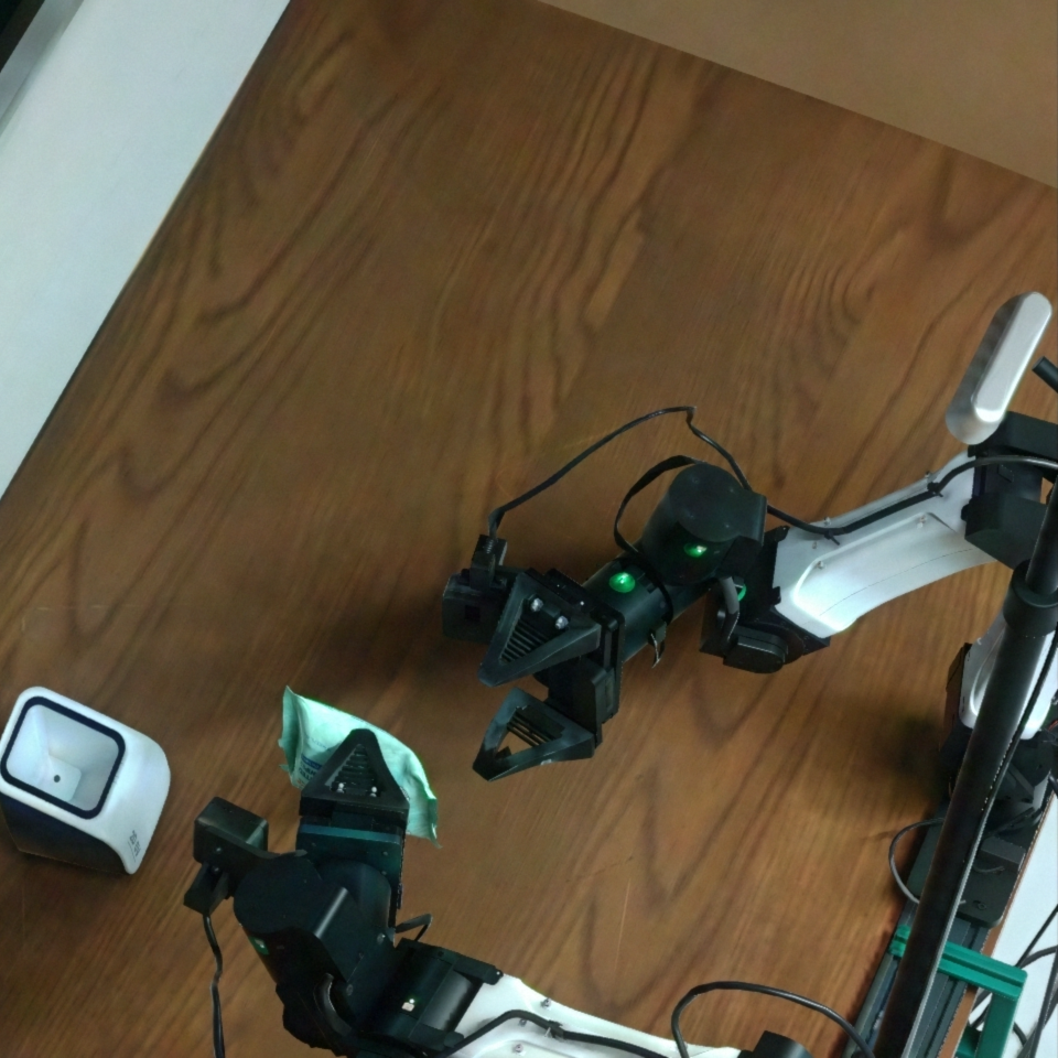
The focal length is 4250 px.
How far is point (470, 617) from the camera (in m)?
2.849
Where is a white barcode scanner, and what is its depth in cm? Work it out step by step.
Position in the image: (83, 785)
Edge pixels: (47, 857), (105, 715)
Size in pixels = √((105 - 47)² + (857 - 715)²) = 153 px
Actual size ≈ 10.9 cm
Distance = focal length · actual size / size in pixels = 4250 · 10.9 / 153 = 302.8 cm
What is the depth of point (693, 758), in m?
3.065
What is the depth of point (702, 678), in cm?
310.1
